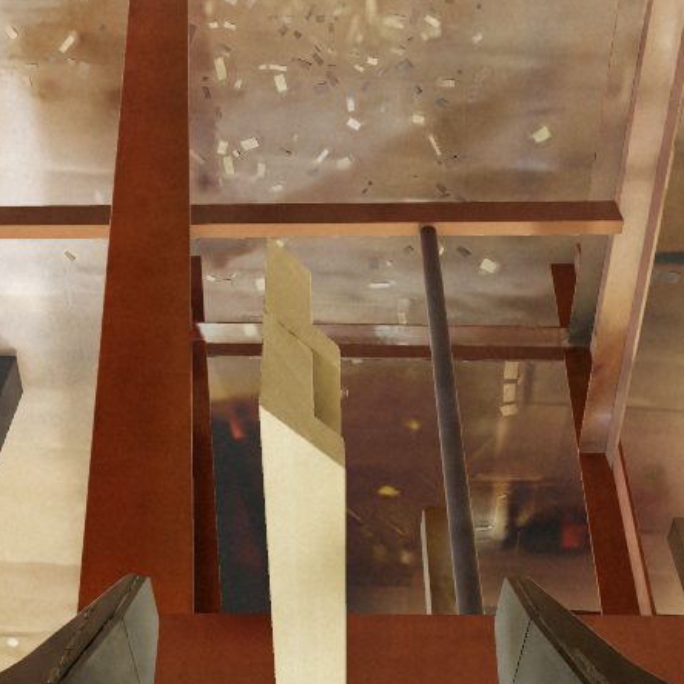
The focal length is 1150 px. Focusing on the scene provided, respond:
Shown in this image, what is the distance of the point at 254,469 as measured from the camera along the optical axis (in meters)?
1.43

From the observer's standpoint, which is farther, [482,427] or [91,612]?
[482,427]

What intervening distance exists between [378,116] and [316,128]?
0.06 m

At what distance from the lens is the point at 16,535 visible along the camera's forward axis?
149.5cm

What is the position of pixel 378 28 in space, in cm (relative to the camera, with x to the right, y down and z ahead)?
(3.4, -29.8, 112.7)

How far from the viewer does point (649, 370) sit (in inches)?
52.96

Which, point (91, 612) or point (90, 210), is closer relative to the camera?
point (91, 612)

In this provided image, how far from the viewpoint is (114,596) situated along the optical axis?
133mm

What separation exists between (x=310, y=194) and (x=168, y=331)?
87.1 centimetres

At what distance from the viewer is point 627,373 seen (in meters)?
0.87

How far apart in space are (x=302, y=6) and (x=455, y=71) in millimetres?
161

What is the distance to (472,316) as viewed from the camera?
130.5cm

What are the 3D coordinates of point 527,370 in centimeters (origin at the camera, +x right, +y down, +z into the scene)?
(21.6, 3.4, 134.6)

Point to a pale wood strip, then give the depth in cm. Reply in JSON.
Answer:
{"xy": [316, 677], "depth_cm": 16.8}

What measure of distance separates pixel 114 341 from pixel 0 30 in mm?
861

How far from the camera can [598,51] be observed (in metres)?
1.14

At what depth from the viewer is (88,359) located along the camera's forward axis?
1339 millimetres

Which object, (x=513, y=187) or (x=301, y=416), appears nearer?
(x=301, y=416)
